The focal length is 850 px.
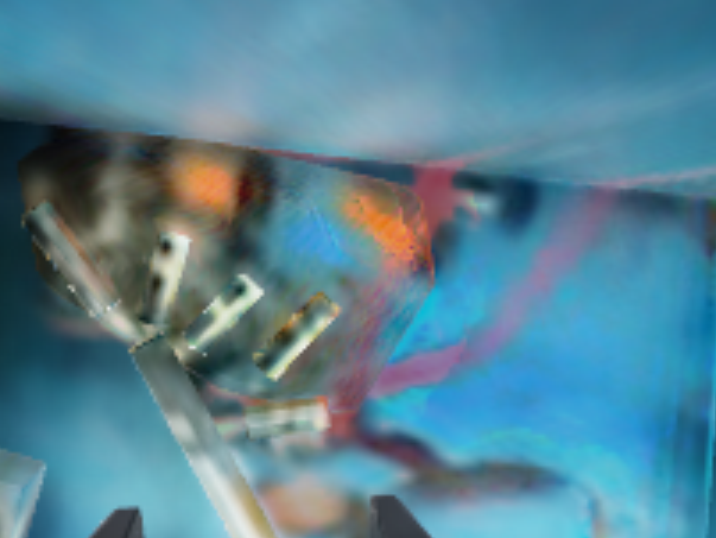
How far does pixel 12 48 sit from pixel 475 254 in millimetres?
66

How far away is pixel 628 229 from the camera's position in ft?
0.385

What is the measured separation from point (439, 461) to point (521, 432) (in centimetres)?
1.2

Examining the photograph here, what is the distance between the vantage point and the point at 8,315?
0.361 ft

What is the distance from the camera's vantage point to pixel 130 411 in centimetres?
11.3

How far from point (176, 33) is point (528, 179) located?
0.215ft

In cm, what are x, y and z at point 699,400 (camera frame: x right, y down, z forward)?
(4.6, 1.8, 12.1)

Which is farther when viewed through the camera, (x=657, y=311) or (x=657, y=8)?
(x=657, y=311)

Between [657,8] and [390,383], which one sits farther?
[390,383]

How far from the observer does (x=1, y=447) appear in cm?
11.2

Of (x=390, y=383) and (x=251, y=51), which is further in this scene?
(x=390, y=383)

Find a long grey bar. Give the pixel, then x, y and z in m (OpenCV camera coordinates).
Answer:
(258, 536), at (-0.013, 0.034, 0.111)

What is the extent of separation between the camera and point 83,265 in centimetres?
10.7

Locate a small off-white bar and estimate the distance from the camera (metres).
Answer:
[229,301], 0.109 metres

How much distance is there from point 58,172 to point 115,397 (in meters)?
0.030

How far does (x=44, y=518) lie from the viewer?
0.371 feet

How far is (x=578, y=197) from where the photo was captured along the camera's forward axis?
11.6 cm

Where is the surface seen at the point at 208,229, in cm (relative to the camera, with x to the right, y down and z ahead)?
(-2.0, -0.5, 11.0)

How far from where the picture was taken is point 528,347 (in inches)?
4.63
